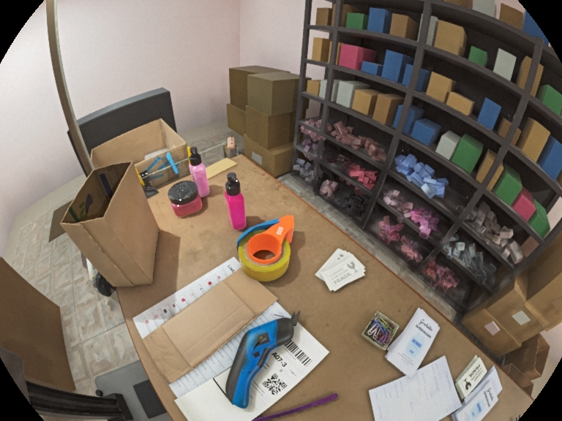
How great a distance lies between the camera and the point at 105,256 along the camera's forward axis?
329 millimetres

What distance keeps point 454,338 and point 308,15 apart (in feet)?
6.599

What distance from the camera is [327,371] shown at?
32.9 cm

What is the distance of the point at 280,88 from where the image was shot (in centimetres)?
165.2

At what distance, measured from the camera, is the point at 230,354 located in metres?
0.347

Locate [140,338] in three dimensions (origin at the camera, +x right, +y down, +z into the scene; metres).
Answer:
(-0.296, 0.271, 0.339)

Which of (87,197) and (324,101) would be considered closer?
(87,197)

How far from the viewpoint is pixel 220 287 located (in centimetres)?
44.2

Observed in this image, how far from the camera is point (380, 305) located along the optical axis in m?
0.431

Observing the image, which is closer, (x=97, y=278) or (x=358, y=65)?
(x=97, y=278)

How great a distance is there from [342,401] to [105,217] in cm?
52.9

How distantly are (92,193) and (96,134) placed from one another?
0.813m

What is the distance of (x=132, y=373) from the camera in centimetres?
73.6

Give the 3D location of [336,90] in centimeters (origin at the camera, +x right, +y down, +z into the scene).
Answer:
(43.1, -92.8, 147.2)

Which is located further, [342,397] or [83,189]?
[83,189]

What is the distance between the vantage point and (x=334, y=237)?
570 millimetres

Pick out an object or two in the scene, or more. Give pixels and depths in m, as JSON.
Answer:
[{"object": "brown cardboard box", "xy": [97, 215], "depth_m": 0.390}, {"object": "white printed list sheet", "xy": [161, 316], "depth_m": 0.383}, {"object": "blue electric scissors", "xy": [249, 349], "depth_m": 0.331}, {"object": "dark pink pump bottle", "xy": [239, 210], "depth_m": 0.524}]

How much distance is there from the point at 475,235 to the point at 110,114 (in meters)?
2.220
